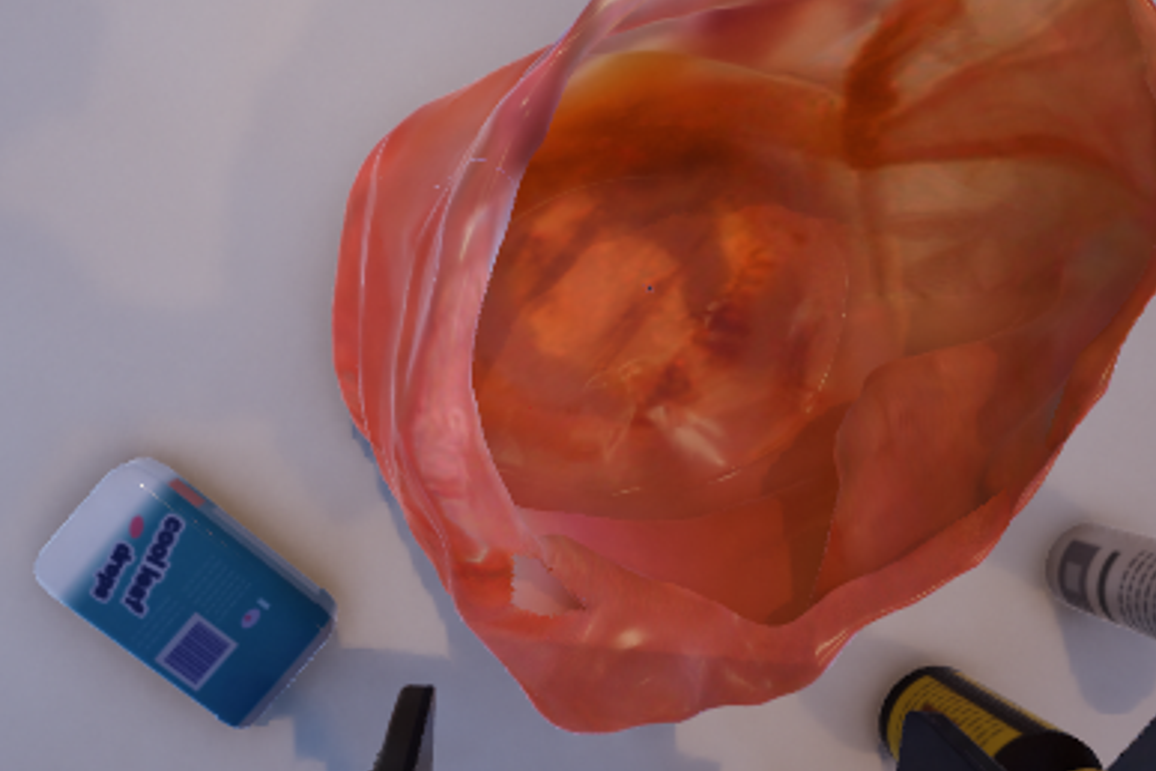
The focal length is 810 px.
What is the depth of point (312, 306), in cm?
32.5
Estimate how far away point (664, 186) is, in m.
0.331
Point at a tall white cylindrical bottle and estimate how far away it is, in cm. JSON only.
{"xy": [1124, 566], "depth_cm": 33.7}
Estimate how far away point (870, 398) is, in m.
0.255
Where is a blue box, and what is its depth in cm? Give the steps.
Location: (186, 548)
Endpoints: (77, 506), (295, 675)
Span in the image = √((295 - 77)² + (675 - 506)²) = 276 px
Physical span ≈ 10.0 cm
Depth = focal length × physical span / span in the image = 810 × 10.0 / 276 = 29.3 cm
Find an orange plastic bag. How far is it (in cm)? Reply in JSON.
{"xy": [882, 103], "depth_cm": 28.2}
